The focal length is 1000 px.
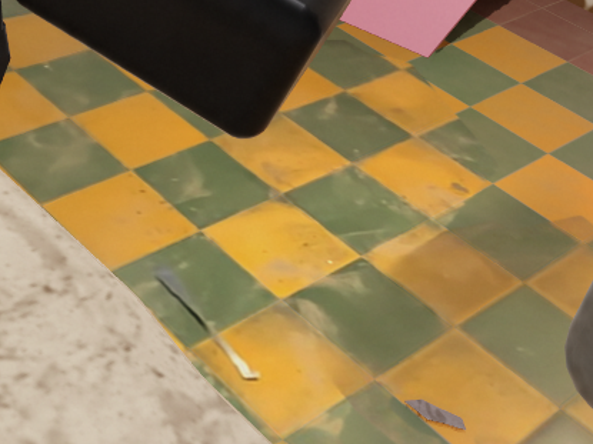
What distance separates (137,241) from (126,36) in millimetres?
1582

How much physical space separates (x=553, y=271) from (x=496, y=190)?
232mm

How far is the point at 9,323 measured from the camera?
0.365m

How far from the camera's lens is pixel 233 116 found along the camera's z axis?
0.436ft

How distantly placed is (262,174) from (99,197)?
0.328m

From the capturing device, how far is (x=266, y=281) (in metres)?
1.683

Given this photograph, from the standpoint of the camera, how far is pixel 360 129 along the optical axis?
2.106m

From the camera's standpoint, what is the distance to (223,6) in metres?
0.124

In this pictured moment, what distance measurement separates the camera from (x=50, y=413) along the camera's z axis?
1.109 feet

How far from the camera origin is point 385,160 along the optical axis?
6.669ft

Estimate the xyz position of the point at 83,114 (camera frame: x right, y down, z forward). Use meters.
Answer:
(-0.425, -0.214, 1.950)

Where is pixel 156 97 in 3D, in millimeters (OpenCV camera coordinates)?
(-291, -259, 2049)

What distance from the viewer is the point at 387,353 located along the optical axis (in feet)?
5.298

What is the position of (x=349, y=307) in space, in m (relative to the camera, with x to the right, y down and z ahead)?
(0.083, 0.140, 1.677)

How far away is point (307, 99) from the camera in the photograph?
2158 mm
